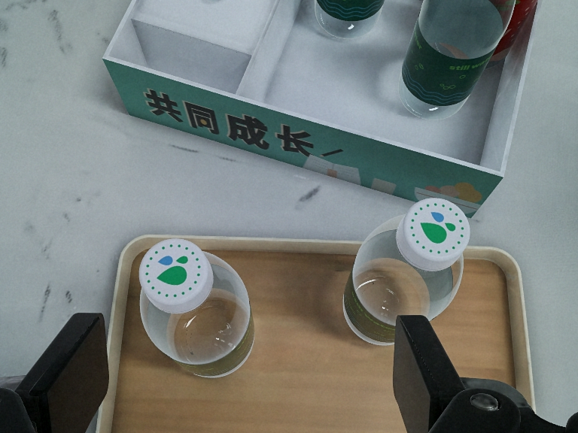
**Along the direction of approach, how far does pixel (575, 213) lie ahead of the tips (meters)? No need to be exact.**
0.33

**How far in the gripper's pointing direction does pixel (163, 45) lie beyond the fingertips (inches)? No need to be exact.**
14

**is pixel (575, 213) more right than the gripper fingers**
yep

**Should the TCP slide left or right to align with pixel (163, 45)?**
left

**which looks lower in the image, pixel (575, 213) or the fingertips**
the fingertips

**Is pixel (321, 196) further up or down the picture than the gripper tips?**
up

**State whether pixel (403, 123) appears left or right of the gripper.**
right

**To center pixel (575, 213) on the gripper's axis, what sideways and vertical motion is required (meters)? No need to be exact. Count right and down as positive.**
(0.24, 0.06)

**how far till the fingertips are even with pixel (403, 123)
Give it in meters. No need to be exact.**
0.37

